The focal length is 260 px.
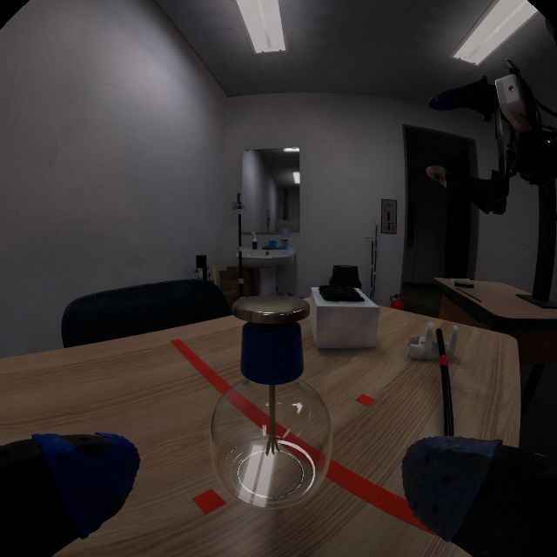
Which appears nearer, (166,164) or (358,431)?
(358,431)

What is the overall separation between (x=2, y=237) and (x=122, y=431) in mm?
827

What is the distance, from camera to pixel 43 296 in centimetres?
67.1

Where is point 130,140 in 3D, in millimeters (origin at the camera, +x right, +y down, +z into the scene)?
(-790, -734, 1075)

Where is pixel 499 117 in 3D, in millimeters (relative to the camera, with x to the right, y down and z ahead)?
(251, -183, 173)

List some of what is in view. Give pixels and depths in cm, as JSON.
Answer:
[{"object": "clear glass container", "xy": [258, 452], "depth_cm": 12.7}, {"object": "stopper", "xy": [277, 351], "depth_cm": 14.2}, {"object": "black rod", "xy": [446, 379], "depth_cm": 26.9}, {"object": "white box", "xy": [331, 331], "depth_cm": 42.9}, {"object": "white plastic holder", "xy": [418, 348], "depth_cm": 37.6}]

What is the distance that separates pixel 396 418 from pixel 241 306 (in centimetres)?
23.5

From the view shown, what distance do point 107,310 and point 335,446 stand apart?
1.698 feet

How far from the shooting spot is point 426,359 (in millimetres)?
373

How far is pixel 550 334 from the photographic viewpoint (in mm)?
490

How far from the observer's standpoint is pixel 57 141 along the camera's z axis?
628mm

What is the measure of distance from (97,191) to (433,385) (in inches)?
52.49

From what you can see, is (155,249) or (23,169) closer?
(23,169)

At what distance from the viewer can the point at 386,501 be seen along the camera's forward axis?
13.8cm

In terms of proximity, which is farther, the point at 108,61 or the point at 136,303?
the point at 108,61

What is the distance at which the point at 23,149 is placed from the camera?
19.08 inches

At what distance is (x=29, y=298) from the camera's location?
0.604 metres

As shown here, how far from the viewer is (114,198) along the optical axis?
1.047m
